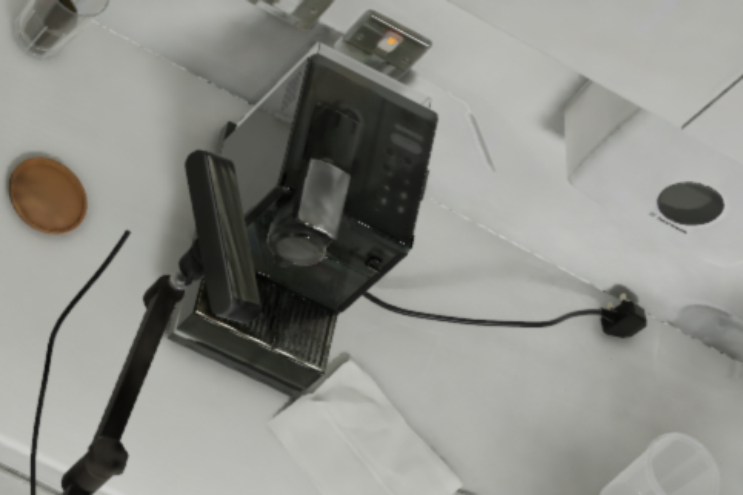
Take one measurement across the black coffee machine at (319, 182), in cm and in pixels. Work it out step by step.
Real size ≈ 26.4 cm
Endpoints: (271, 279), (375, 70)
Size in pixels = sqrt((375 - 271)^2 + (279 - 70)^2) = 233 px
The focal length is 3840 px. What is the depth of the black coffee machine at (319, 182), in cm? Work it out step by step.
Depth = focal length * real size / size in pixels = 3840 * 26.4 / 233 = 435.1 cm
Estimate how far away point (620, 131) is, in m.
4.232
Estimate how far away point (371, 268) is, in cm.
426.8
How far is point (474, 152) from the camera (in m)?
4.519
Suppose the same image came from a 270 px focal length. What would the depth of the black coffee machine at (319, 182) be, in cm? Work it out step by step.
Depth = focal length * real size / size in pixels = 270 * 26.4 / 233 = 30.6 cm
